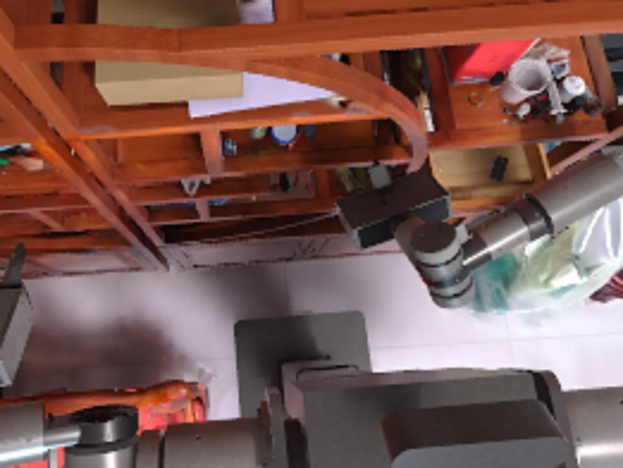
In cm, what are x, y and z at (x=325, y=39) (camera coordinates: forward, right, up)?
(61.8, 1.4, 20.4)

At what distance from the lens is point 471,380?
762 mm

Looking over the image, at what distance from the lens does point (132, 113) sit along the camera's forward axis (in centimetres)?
80.1

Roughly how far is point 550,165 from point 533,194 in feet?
1.819

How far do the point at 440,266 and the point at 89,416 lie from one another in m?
0.472

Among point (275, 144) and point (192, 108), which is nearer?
point (192, 108)

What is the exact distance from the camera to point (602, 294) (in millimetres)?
2331

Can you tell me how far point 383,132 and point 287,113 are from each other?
0.313m

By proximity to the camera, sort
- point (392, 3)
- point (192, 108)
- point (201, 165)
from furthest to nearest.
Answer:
point (201, 165) > point (192, 108) > point (392, 3)

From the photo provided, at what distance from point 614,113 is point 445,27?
54.5 cm

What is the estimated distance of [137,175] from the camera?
3.381ft

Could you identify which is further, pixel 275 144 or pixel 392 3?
pixel 275 144

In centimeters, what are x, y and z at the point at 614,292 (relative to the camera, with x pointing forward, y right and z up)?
(225.3, 102.2, -18.3)

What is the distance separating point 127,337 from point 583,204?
72.25 inches

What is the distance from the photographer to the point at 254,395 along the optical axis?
7.306ft

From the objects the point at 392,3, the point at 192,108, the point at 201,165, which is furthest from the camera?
the point at 201,165

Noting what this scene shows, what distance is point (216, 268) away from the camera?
7.602 ft

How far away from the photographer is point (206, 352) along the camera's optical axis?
2.261 metres

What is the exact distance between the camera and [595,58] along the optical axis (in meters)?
1.097

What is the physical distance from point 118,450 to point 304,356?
1.523 m

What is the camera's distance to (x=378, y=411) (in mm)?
744

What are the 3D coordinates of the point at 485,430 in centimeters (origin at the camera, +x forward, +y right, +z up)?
(57.5, 14.7, -16.7)
